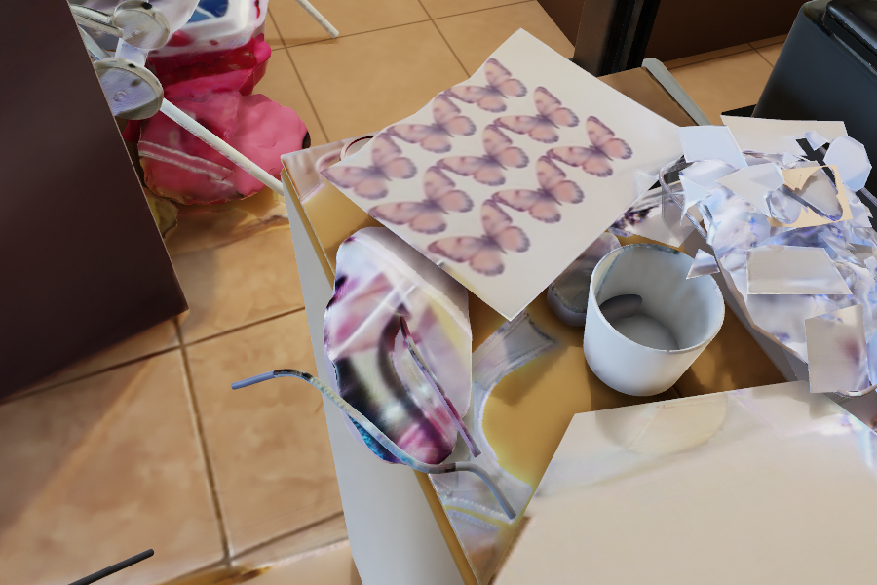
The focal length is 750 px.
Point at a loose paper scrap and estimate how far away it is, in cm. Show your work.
Pixel: (848, 356)
Edges: (833, 311), (839, 389)
Size in the image = sqrt((839 - 833)**2 + (389 - 311)**2) = 78 px
Physical size ~ 4.2 cm
Distance = focal length * physical size / size in the image = 750 * 4.2 / 78 = 40.4 cm
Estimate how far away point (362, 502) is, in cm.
73.4
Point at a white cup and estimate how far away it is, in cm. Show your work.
Pixel: (618, 350)
Edges: (594, 372), (692, 258)
Size in the image = sqrt((692 - 594)**2 + (372 - 258)**2) = 150 px
Physical size ~ 8.5 cm
Distance = focal length * physical size / size in the image = 750 * 8.5 / 150 = 42.5 cm
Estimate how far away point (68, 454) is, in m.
1.254
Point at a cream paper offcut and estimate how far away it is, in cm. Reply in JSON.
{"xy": [799, 175], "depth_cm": 45.9}
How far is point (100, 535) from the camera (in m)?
1.178
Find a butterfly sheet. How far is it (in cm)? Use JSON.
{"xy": [489, 198], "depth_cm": 47.0}
